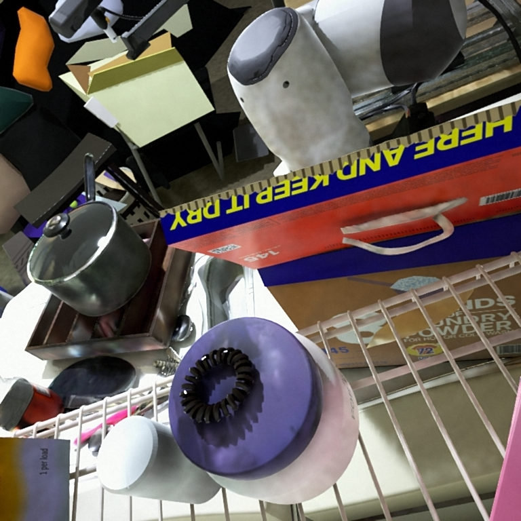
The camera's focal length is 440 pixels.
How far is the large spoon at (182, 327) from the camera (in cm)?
81.7
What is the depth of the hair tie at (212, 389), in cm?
23.3
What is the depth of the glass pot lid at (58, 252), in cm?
75.6
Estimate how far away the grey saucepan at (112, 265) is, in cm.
78.1
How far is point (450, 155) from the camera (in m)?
0.244
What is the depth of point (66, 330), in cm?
89.4
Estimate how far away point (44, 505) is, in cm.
31.0
